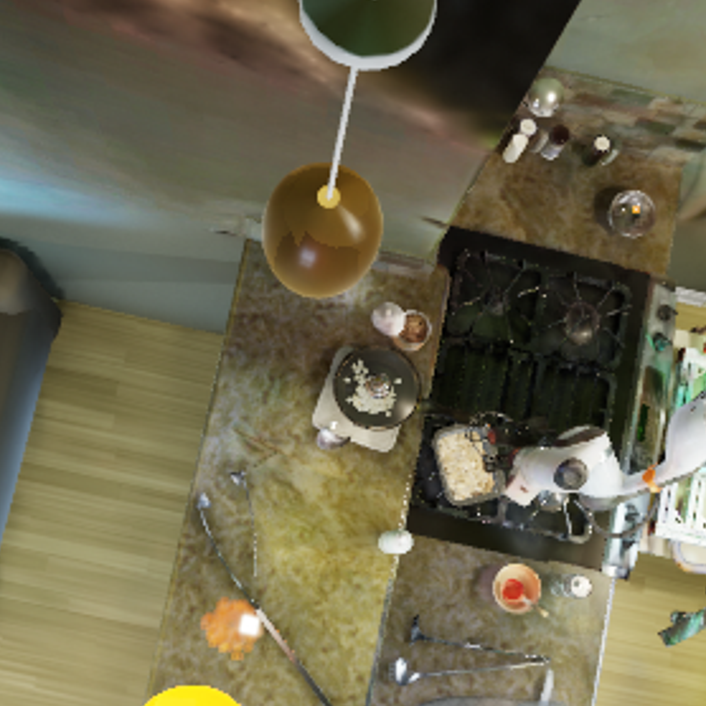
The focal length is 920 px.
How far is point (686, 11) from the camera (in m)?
1.840
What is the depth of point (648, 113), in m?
2.206
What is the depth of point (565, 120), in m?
2.318
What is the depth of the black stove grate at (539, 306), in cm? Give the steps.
Real span ≈ 22.8 cm
Edge pixels: (529, 352), (548, 268)
Span in the image = √((548 - 529)² + (352 - 268)²) = 86 px
Depth = focal length · real span / span in the image = 920 · 22.8 / 86 = 243.9 cm
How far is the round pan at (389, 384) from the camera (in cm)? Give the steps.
Real span ≈ 18.8 cm
Edge pixels: (335, 387), (418, 387)
Span in the image = 418 - 335 = 83 px
Depth = focal length · real span / span in the image = 920 · 18.8 / 83 = 208.4 cm
